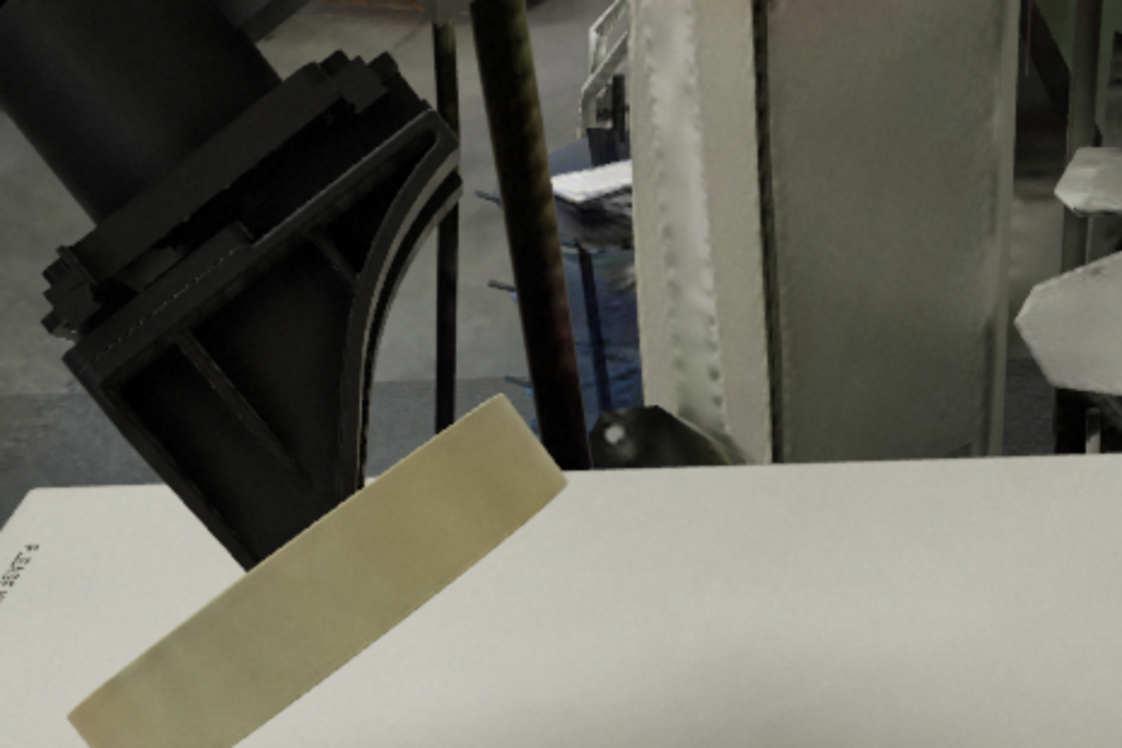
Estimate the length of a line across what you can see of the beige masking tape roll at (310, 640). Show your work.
Real size ≈ 2.4 cm
Opposite edges: (280, 549), (358, 653)
Apparent size = √((358 - 280)² + (653 - 549)²) = 130 px
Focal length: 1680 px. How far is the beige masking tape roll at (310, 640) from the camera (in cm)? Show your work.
Depth = focal length · real size / apparent size = 1680 · 2.4 / 130 = 31.0 cm
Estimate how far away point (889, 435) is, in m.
1.343
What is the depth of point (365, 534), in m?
0.312
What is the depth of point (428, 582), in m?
0.315
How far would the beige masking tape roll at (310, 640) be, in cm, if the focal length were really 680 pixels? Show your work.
Depth = focal length · real size / apparent size = 680 · 2.4 / 130 = 12.6 cm
